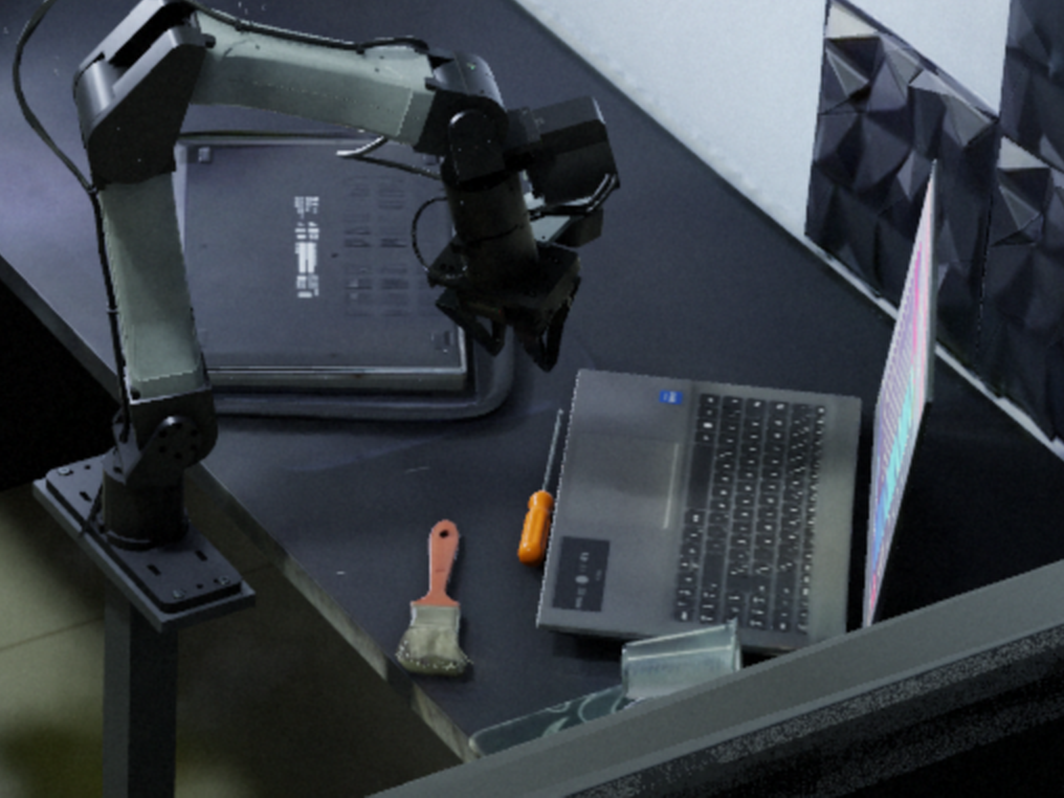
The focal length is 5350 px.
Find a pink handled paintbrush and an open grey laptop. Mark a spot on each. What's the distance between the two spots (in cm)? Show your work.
Pink handled paintbrush: at (417, 650), depth ≈ 396.3 cm
Open grey laptop: at (650, 562), depth ≈ 405.8 cm
Difference across the image ≈ 18.2 cm
Depth difference = 405.8 - 396.3 = 9.5 cm
Distance = √(difference across the image² + depth difference²) = √(18.2² + 9.5²) = 20.5 cm
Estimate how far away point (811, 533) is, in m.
4.11
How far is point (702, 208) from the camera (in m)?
4.56
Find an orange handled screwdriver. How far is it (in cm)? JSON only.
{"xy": [539, 516], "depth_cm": 411.7}
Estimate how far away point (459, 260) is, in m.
4.05
